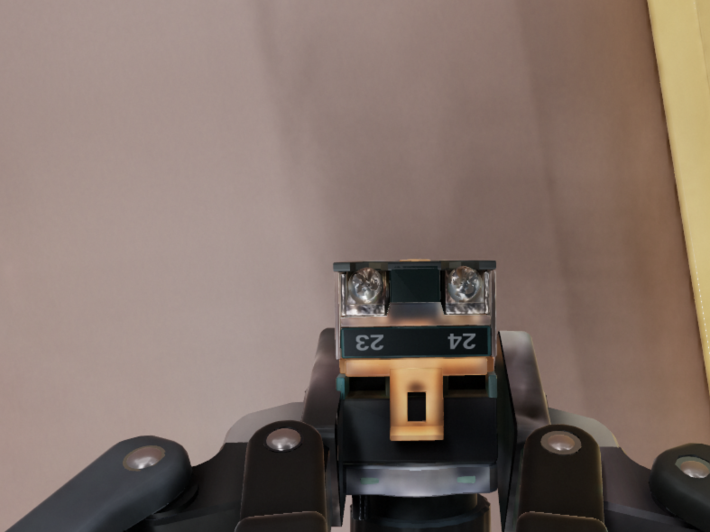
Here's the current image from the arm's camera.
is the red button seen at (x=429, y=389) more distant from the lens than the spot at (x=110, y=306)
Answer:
no
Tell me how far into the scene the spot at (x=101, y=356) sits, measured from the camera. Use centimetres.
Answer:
30.3cm
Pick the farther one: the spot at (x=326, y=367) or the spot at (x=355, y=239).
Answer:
the spot at (x=355, y=239)
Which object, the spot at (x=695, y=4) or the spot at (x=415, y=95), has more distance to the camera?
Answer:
the spot at (x=415, y=95)
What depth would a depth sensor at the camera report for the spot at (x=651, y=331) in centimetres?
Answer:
28.4cm
